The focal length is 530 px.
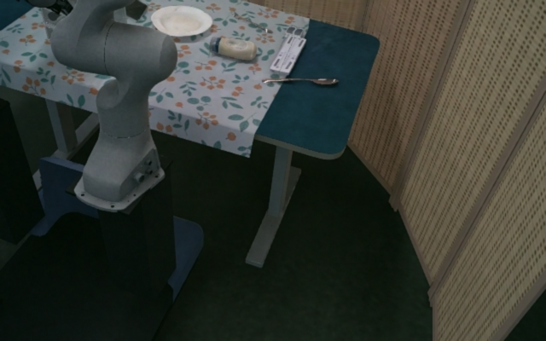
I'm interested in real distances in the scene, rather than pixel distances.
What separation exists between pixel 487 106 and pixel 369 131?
30.22 inches

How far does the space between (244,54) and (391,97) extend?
0.699m

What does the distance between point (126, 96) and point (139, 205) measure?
1.013 ft

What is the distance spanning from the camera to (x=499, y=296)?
1307mm

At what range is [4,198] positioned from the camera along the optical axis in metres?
1.569

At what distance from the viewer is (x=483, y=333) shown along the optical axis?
1.361 m

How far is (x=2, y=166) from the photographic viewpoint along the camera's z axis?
4.980 feet

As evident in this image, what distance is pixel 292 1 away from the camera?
208.7 centimetres

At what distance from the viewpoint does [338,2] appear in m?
2.069

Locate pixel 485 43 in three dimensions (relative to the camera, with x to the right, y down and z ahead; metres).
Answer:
(0.619, -0.373, 1.543)

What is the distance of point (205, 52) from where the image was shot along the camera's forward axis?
1.712 meters

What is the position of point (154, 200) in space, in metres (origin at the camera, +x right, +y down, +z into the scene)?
(-0.302, 0.078, 1.352)

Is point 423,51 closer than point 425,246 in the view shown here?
Yes

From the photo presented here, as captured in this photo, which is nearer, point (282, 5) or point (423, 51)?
point (423, 51)

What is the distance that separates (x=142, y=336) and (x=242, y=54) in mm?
944

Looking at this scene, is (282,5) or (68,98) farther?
(282,5)

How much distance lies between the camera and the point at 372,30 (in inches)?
81.87
